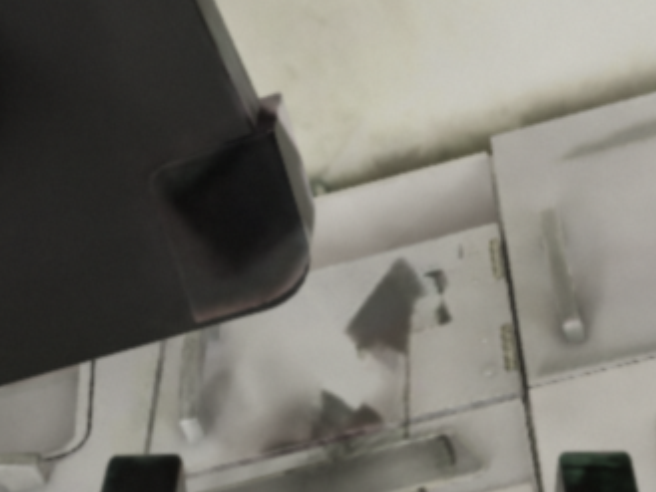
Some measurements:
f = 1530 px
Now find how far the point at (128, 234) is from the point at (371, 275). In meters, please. 0.698
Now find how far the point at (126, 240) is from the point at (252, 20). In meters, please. 0.839
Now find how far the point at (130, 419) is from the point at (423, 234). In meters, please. 0.296
